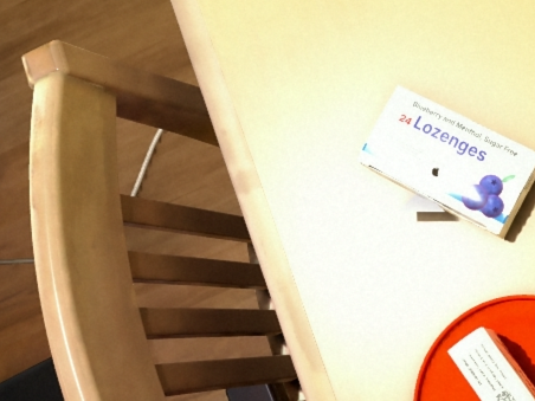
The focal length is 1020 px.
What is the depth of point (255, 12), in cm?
83.3
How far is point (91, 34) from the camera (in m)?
1.770
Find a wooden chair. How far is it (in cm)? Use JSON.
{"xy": [97, 278], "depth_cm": 73.5}
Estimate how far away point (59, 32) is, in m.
1.786
